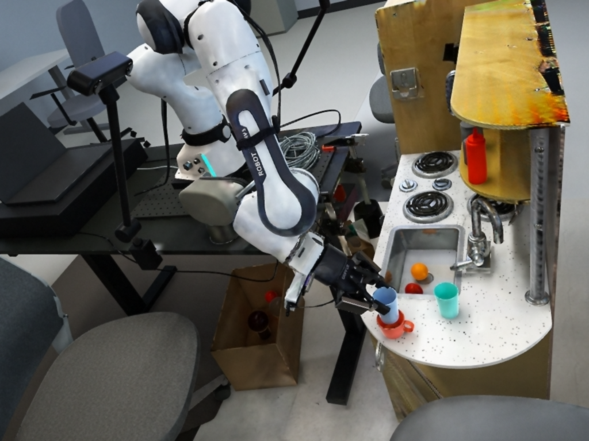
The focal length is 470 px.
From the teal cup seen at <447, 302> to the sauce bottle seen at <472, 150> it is 0.3 m.
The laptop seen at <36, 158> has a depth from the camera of 1.7 m.
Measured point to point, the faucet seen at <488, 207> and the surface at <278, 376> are 1.0 m apart.
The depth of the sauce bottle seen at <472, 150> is 0.9 m.
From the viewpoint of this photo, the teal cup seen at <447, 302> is 0.9 m away.
